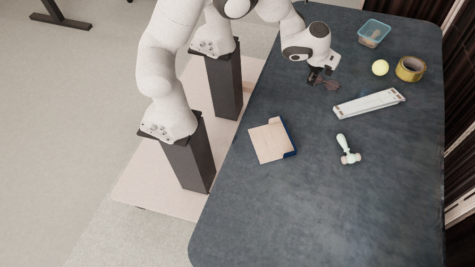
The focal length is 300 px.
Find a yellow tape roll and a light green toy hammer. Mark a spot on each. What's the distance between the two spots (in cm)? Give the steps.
Yellow tape roll: pixel (416, 76), depth ≈ 134.4 cm
Light green toy hammer: pixel (341, 139), depth ≈ 114.8 cm
Difference across the image ≈ 47.5 cm
Depth difference = 134.4 − 114.8 = 19.6 cm
Straight-line distance = √(difference across the image² + depth difference²) = √(47.5² + 19.6²) = 51.4 cm
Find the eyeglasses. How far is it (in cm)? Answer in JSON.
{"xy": [331, 84], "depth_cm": 132.3}
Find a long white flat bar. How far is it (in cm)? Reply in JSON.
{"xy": [357, 106], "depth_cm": 125.5}
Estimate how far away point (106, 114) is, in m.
2.169
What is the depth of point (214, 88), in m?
1.640
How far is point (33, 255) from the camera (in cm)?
161.9
